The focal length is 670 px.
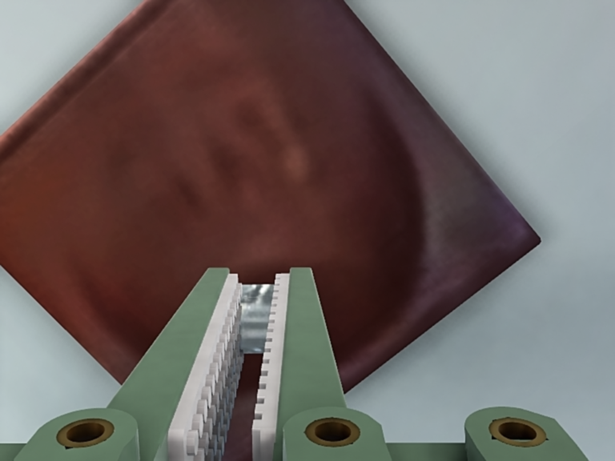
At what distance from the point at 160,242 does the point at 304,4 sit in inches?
2.53

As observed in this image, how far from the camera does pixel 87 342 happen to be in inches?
6.54

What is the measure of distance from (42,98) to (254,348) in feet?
0.243

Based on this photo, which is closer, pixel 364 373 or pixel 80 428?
pixel 80 428

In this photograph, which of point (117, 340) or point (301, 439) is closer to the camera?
point (301, 439)

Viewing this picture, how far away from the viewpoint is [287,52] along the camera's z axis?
0.491 ft

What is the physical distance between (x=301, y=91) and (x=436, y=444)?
94 millimetres

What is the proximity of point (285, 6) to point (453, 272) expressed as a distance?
0.073 meters

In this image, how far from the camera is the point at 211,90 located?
15.2 centimetres

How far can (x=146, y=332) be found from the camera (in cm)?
16.5

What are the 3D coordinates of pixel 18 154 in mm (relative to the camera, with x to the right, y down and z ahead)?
(-67, -17, 155)

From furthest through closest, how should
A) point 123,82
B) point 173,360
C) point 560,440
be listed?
point 123,82 → point 173,360 → point 560,440

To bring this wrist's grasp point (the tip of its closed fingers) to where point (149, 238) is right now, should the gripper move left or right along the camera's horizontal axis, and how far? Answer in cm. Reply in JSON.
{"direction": "left", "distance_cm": 2.7}

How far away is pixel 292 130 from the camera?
0.154m

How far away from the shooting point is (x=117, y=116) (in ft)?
0.502

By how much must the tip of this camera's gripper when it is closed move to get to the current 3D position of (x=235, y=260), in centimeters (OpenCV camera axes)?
(-0.7, -1.3, 1.3)

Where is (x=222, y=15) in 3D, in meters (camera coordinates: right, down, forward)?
(-0.019, -0.047, 0.148)

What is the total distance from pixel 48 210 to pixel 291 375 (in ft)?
0.292

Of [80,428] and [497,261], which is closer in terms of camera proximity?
[80,428]

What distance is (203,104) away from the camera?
0.500 ft

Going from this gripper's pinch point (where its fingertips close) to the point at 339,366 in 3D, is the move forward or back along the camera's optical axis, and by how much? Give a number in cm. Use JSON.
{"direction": "forward", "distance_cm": 1.9}

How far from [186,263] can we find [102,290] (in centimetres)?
2.2

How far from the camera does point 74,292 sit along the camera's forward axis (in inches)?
6.41

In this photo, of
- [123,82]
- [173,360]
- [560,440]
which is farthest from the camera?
[123,82]

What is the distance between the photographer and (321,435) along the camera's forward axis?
0.245 ft

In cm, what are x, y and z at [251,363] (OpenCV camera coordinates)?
(-1.4, 3.3, 16.7)

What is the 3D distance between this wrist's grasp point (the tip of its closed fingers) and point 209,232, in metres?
0.026
